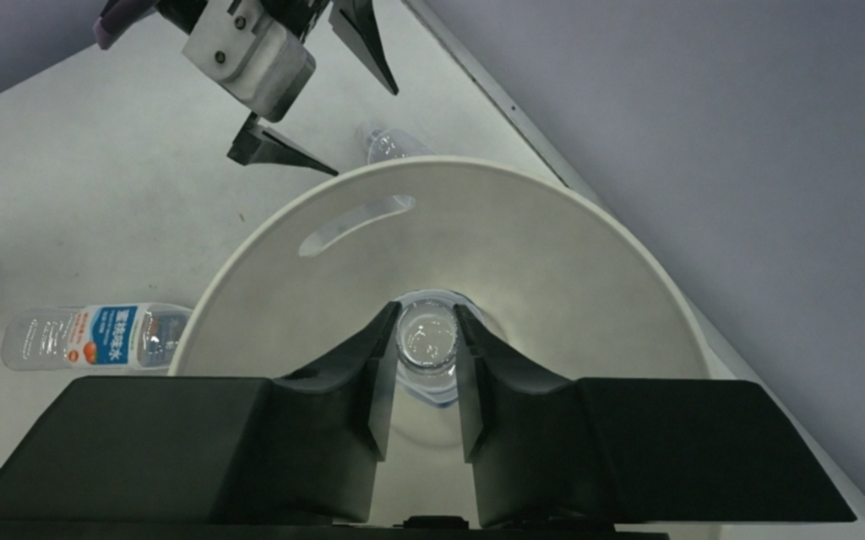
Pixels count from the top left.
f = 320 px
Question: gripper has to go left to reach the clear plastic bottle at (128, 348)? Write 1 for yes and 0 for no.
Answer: 1

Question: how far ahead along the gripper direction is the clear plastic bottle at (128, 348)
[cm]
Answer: 5.3 cm more.

